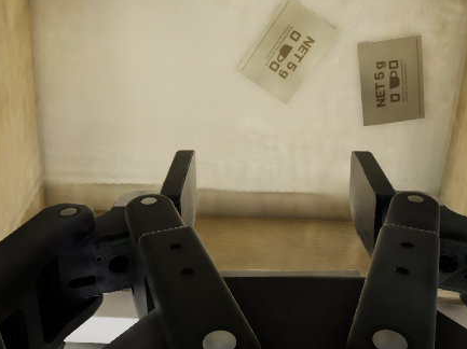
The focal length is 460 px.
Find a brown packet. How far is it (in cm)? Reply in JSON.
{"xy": [403, 96], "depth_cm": 33.8}
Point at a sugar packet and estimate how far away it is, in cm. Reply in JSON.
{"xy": [292, 41], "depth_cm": 32.5}
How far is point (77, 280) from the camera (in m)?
0.112
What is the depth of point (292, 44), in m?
0.326
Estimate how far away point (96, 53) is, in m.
0.329
